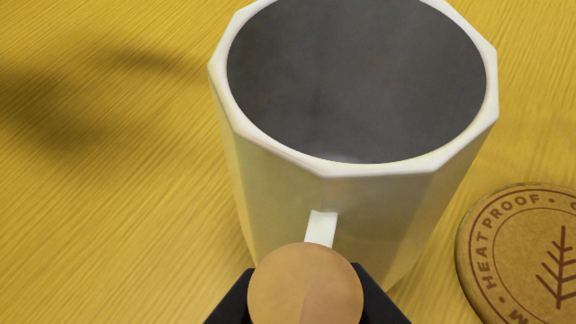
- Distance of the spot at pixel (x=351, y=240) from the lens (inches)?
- 5.2 inches
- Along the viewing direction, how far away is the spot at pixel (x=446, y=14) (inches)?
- 5.4 inches
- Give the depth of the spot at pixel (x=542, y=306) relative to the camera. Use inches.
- 8.0 inches
